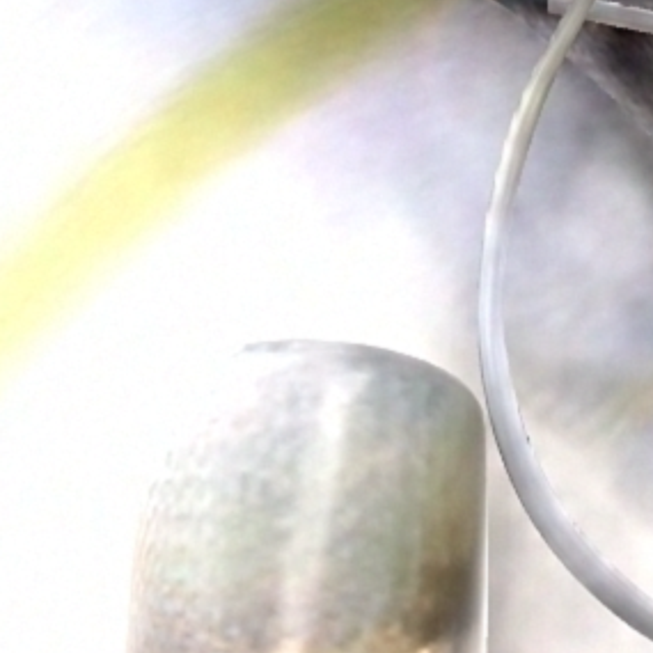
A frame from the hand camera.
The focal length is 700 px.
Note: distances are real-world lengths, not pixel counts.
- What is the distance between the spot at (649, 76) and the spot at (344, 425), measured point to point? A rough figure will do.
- ~15 centimetres
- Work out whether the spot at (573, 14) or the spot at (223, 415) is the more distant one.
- The spot at (573, 14)
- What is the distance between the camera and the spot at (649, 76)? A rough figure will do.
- ~18 centimetres
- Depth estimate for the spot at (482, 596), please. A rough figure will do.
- ~10 centimetres
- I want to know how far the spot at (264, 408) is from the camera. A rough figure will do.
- ~10 centimetres
